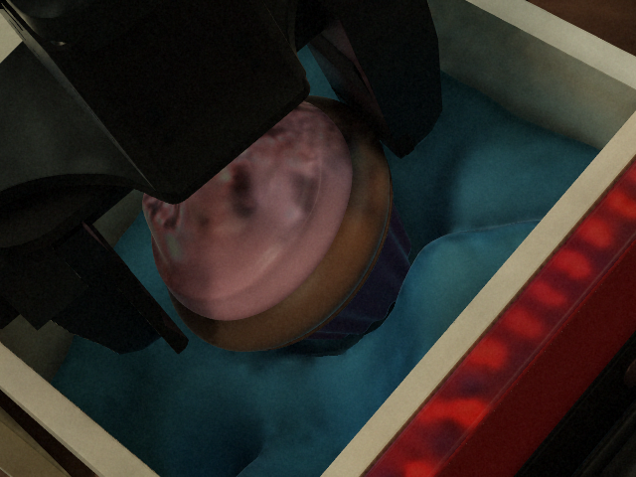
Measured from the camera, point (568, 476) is 12.7 in away.
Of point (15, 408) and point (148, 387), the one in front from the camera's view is point (148, 387).
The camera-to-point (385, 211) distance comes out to 13.3 in.
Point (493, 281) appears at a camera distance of 12.0 in.
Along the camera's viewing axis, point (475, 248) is 13.0 in out.
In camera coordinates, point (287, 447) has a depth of 14.0 in.
